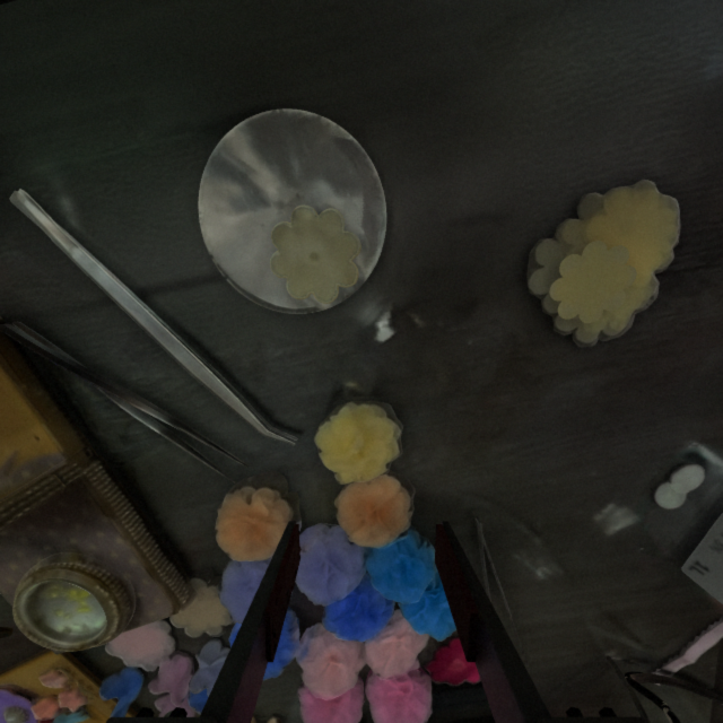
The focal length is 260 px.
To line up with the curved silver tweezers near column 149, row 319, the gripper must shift left.
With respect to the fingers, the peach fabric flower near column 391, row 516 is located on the right.
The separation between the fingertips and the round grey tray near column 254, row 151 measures 204mm.
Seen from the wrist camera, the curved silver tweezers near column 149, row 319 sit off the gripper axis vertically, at 114mm up.
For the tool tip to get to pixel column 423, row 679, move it 42mm to the right, 151mm down and 43mm forward.
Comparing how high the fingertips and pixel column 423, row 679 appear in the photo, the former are higher.
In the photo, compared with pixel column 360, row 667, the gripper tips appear higher.
